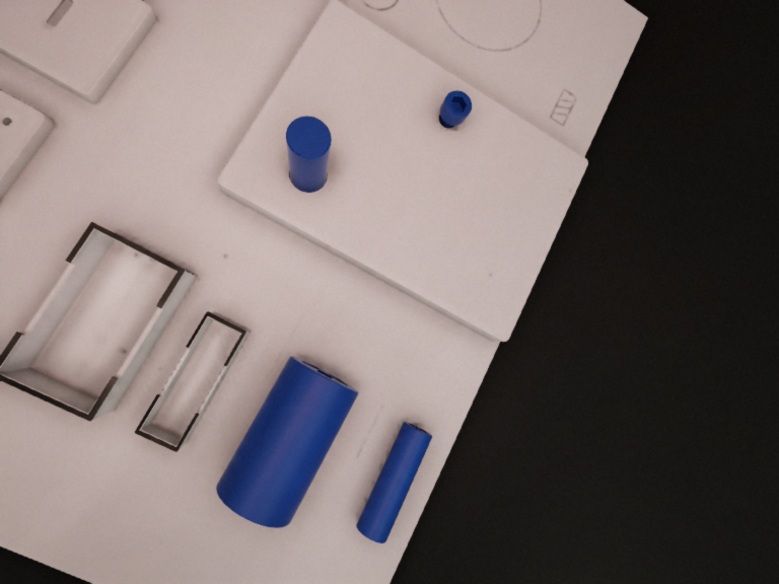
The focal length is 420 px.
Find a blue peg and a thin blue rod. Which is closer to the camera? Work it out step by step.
Blue peg: pixel (303, 130), depth ≈ 15.2 cm
Thin blue rod: pixel (379, 521), depth ≈ 17.9 cm
Depths: 15.2 < 17.9
Closer to the camera: blue peg
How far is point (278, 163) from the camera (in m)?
0.185
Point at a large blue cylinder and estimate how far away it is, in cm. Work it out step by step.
Pixel: (297, 408)
Edge pixels: (245, 518), (324, 370)
Size in the image = √((324 - 245)² + (518 - 370)²) = 168 px
Actual size ≈ 5.9 cm
Distance = focal length × actual size / size in the image = 420 × 5.9 / 168 = 14.8 cm
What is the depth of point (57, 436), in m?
0.172
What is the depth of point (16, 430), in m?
0.169
